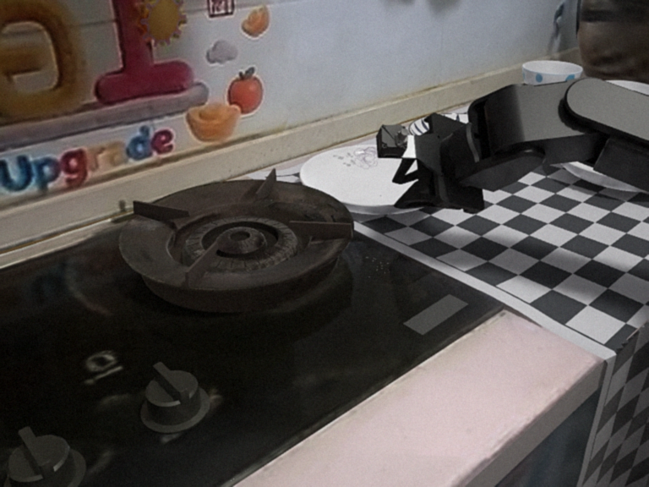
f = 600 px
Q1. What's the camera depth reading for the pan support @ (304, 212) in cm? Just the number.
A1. 71.3

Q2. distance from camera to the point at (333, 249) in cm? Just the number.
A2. 62.1

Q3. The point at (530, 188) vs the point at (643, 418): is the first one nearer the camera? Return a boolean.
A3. false

